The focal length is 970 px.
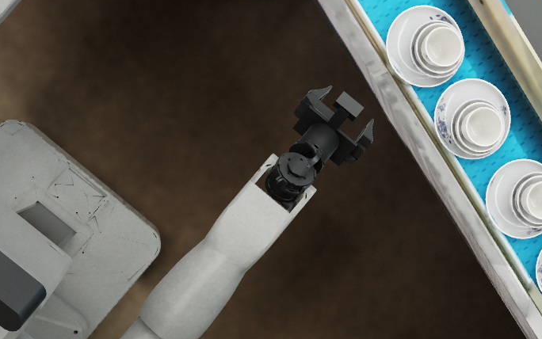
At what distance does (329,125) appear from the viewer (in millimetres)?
1588

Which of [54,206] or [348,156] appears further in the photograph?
[54,206]

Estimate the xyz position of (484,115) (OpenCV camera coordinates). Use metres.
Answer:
(0.406, -0.103, 1.839)

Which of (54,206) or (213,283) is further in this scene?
(54,206)

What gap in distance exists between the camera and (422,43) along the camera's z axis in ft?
5.93

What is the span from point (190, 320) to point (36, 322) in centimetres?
84.8

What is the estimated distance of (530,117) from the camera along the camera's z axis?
190.1cm

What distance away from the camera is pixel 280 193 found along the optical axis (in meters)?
1.54

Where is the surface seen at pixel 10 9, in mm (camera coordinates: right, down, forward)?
(-392, -242, 1496)

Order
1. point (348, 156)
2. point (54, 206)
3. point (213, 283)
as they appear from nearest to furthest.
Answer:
point (213, 283) < point (348, 156) < point (54, 206)

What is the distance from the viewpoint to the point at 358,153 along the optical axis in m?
1.64

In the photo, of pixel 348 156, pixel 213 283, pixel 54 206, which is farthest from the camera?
pixel 54 206

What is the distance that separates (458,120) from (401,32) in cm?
20.3

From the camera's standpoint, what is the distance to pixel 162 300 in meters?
1.51

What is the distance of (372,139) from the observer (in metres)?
1.62

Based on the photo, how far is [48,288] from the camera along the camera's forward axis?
1.10 meters

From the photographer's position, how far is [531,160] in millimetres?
1874

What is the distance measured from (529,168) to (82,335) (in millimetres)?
1116

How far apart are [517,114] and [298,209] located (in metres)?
0.60

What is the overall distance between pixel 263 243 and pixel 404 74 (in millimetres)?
522

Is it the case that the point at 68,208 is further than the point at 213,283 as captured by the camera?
Yes

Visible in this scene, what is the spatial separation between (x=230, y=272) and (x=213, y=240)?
0.06m

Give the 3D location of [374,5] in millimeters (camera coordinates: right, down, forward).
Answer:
(198, -312, 1860)
